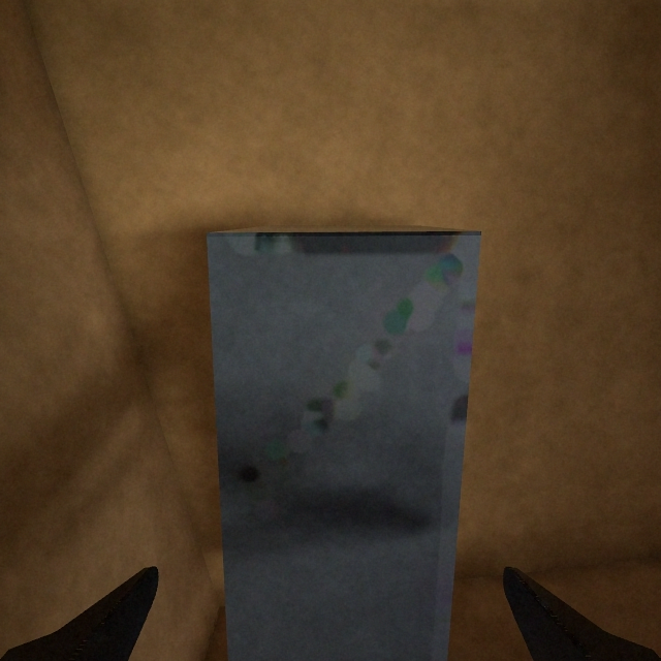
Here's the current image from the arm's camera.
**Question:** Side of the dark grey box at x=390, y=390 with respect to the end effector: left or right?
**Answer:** right

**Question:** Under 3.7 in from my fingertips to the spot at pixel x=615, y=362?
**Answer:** no

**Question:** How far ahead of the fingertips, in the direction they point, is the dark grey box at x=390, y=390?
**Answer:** 1.0 cm

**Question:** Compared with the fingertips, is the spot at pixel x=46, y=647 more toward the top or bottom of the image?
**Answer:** bottom

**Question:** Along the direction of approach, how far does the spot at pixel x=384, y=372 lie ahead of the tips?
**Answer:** 1.0 cm

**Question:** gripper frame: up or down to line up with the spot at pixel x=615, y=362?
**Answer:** up

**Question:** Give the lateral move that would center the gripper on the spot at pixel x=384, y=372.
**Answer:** 1.5 cm to the right

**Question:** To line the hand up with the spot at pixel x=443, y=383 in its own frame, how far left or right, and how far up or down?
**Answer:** 3.1 cm to the right and 4.6 cm up

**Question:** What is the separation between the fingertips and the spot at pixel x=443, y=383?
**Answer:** 5.6 cm

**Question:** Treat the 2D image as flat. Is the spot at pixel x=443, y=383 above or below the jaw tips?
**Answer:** above

